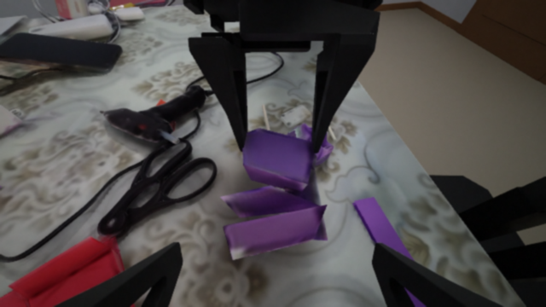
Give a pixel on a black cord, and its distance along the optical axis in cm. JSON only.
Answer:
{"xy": [78, 213], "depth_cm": 19.7}

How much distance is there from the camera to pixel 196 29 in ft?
1.559

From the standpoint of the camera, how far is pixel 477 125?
1.291 meters

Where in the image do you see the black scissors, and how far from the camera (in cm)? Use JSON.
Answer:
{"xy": [111, 227], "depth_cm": 18.7}

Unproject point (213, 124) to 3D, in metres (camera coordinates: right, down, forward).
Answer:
(-0.086, -0.041, 0.286)

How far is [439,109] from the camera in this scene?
1387 millimetres

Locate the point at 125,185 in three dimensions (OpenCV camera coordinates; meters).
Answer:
(-0.172, 0.037, 0.230)

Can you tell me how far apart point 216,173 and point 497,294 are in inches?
10.97

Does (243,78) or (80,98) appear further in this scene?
(80,98)

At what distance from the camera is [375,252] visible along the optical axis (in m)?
0.098

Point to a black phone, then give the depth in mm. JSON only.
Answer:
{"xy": [83, 51], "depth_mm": 376}

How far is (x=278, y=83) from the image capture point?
0.343m

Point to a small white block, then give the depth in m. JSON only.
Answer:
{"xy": [288, 117], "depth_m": 0.281}

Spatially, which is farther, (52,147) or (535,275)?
(535,275)

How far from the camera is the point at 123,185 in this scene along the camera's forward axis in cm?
23.0

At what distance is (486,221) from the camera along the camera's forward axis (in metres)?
0.435

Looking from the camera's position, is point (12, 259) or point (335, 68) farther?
point (12, 259)

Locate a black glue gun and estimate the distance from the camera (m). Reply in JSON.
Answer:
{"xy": [148, 124], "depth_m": 0.251}

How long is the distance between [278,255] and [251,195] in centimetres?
9.1

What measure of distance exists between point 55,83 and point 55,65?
0.032 metres

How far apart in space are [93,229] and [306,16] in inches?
10.54

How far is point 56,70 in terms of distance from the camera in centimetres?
35.6
